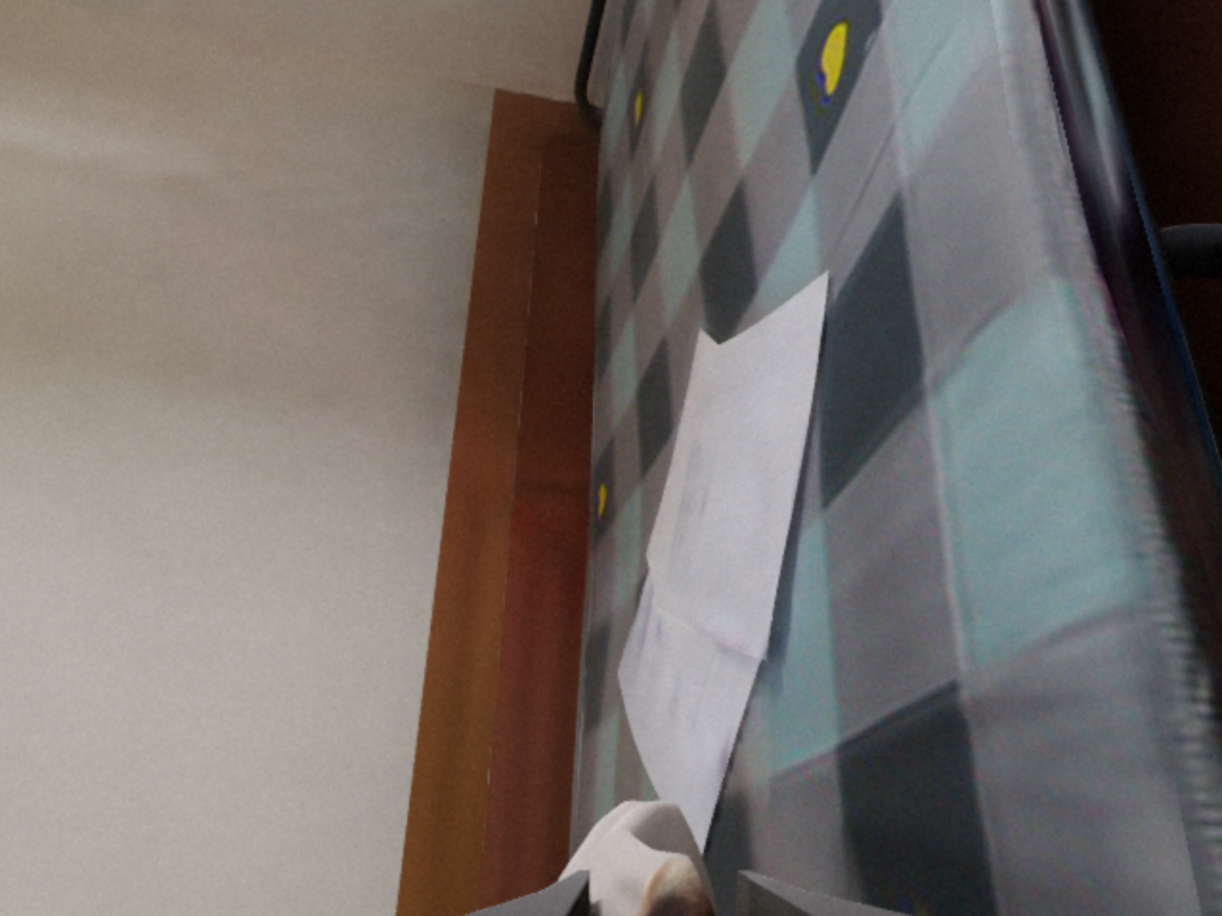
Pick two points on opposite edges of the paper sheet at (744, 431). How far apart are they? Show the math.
Real span: about 21.3 cm
Edge pixels: (708, 636), (765, 317)
Span in pixels = sqrt((765 - 708)^2 + (636 - 317)^2) = 324 px
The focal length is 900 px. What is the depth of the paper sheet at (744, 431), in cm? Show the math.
Distance from the camera = focal length * real span / span in pixels = 900 * 21.3 / 324 = 59.2 cm
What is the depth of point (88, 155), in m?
1.34
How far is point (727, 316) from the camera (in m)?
0.69
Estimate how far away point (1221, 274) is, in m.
0.35
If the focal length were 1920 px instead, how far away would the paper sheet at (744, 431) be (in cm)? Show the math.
Distance from the camera = focal length * real span / span in pixels = 1920 * 21.3 / 324 = 126.2 cm
